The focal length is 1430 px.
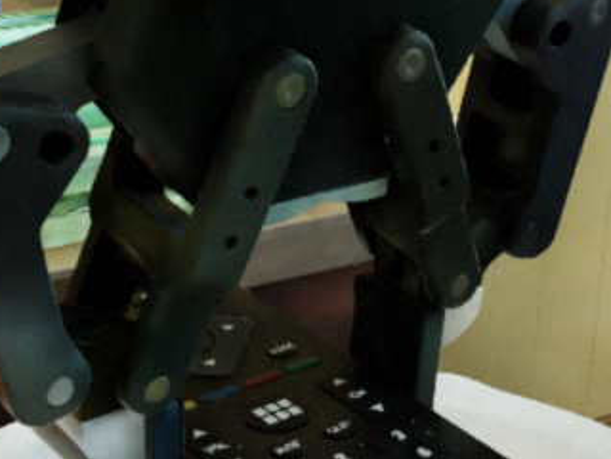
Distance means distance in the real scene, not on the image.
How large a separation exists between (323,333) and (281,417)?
16.15 inches

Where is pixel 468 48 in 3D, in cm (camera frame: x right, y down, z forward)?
(3.0, -3.3, 26.0)

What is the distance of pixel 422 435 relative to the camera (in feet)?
0.91

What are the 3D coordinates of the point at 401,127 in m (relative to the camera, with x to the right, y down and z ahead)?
(0.017, -0.018, 0.250)

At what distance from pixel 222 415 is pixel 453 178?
68mm

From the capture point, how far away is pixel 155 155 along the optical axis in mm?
235

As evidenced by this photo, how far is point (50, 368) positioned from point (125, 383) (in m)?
0.02

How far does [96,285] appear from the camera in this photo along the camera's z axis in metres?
0.26

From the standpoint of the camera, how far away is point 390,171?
263 mm

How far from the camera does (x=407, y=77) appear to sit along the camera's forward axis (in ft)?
0.81

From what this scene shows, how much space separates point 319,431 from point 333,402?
1.1 centimetres

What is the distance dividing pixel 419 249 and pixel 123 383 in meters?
0.06

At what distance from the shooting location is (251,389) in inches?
11.65

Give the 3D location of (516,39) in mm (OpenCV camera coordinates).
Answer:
(40, -36, 272)

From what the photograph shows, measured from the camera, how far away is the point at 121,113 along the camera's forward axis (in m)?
0.23

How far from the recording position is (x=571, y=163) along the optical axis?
28.9cm

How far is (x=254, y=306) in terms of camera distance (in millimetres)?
331
